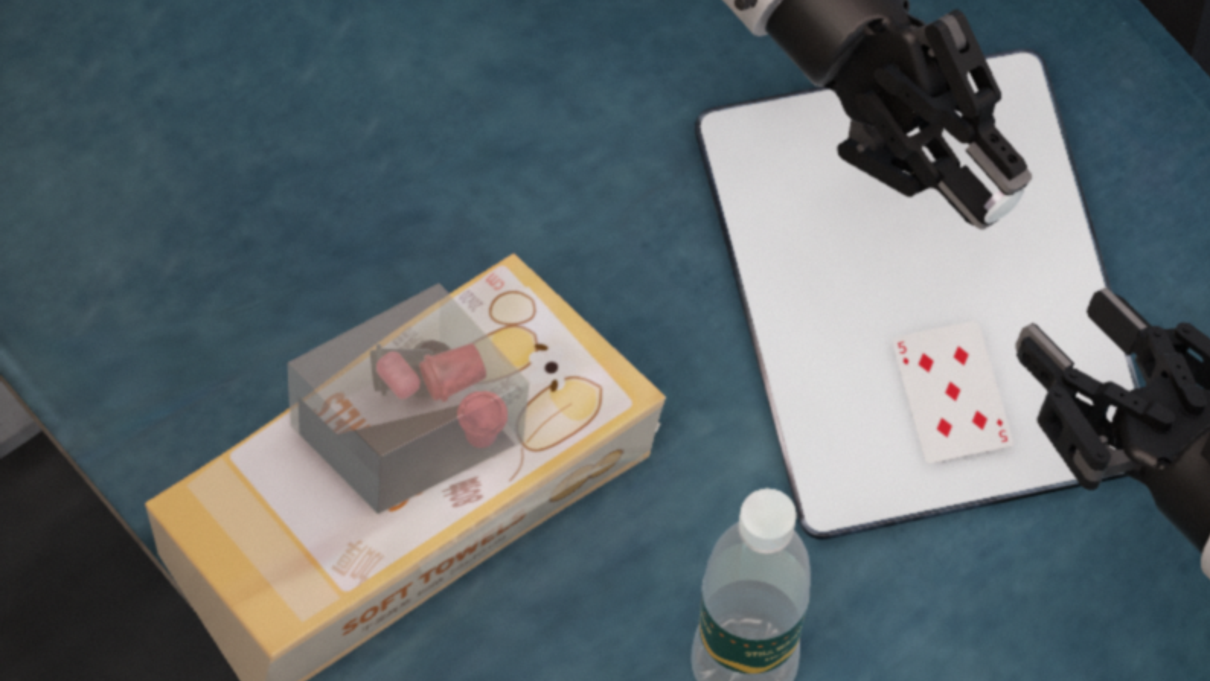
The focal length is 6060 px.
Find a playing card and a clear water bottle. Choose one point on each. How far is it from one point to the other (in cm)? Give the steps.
Playing card: at (950, 378), depth ≈ 365.6 cm
Clear water bottle: at (752, 607), depth ≈ 343.3 cm
Gap in the image plane ≈ 17.4 cm
Depth gap = 365.6 - 343.3 = 22.3 cm
Distance = sqrt(gap in the image plane^2 + depth gap^2) = sqrt(17.4^2 + 22.3^2) = 28.3 cm
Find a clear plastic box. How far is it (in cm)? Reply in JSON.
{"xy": [406, 389], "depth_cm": 346.6}
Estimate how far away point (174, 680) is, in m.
4.324
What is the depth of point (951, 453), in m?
3.635
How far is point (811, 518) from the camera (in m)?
3.615
